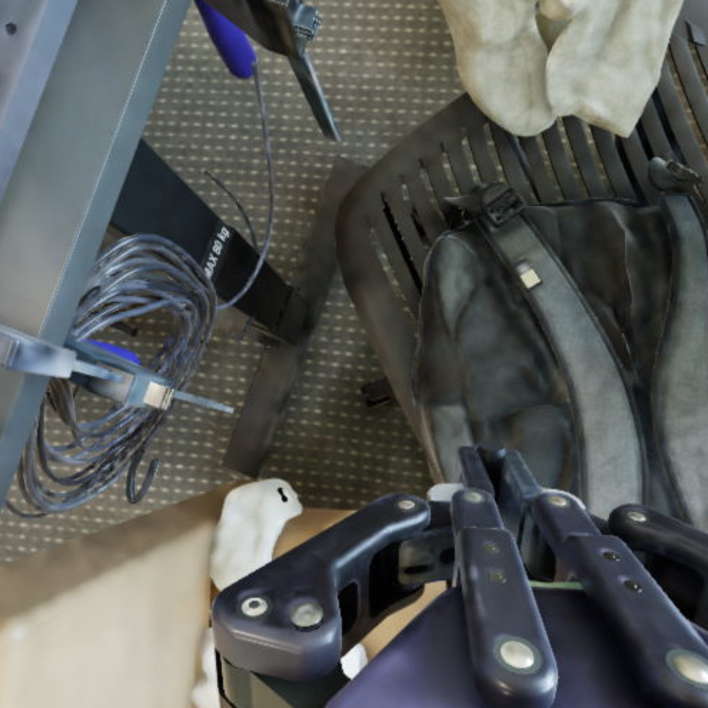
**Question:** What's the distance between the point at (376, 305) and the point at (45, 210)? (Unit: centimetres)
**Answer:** 30.2 cm

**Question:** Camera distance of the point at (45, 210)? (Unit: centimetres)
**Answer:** 24.9 cm

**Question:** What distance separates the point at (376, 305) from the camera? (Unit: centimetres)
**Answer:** 49.5 cm

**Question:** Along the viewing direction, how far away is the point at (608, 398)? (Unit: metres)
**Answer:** 0.372 m

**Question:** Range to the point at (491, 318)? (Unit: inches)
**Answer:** 16.2 in

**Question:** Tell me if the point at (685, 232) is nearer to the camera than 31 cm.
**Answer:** No

